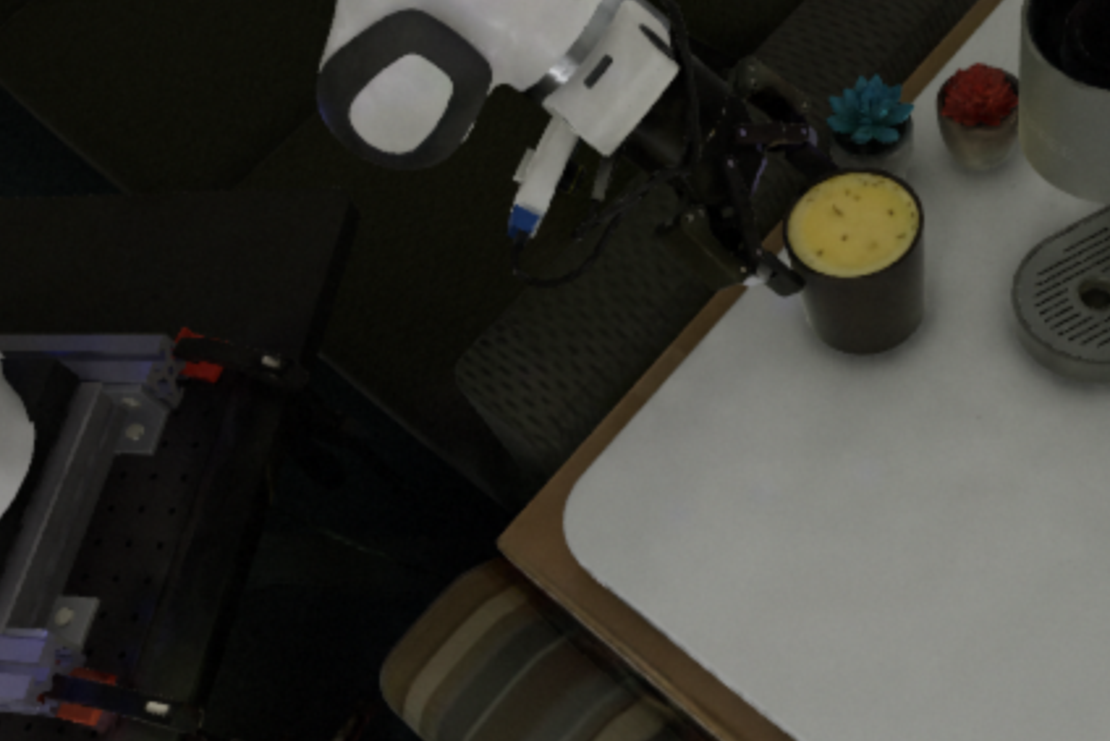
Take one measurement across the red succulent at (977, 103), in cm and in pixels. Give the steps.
Actual size ~ 7.7 cm
Edge pixels: (977, 62), (977, 170)
Apparent size = 170 - 62 = 108 px
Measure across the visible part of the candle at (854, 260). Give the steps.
Actual size ~ 12.7 cm
Edge pixels: (854, 167), (854, 355)
Apparent size = 355 - 167 = 188 px
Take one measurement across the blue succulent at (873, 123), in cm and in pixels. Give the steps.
Actual size ~ 5.9 cm
Edge pixels: (830, 116), (913, 131)
Apparent size = sqrt((913 - 830)**2 + (131 - 116)**2) = 84 px
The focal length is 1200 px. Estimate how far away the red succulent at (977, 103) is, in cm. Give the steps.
Distance from the camera = focal length * actual size / apparent size = 1200 * 7.7 / 108 = 85.6 cm
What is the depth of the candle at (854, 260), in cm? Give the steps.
Distance from the camera = focal length * actual size / apparent size = 1200 * 12.7 / 188 = 81.1 cm
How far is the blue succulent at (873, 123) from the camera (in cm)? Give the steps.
Distance from the camera = focal length * actual size / apparent size = 1200 * 5.9 / 84 = 84.3 cm
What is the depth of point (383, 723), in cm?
150.5
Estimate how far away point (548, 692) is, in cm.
81.5
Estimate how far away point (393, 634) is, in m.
1.562
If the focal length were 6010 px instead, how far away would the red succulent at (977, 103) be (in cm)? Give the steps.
Distance from the camera = focal length * actual size / apparent size = 6010 * 7.7 / 108 = 428.5 cm
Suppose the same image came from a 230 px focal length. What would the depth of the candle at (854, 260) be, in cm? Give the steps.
Distance from the camera = focal length * actual size / apparent size = 230 * 12.7 / 188 = 15.5 cm
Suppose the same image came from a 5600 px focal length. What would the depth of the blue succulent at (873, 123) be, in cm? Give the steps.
Distance from the camera = focal length * actual size / apparent size = 5600 * 5.9 / 84 = 393.3 cm
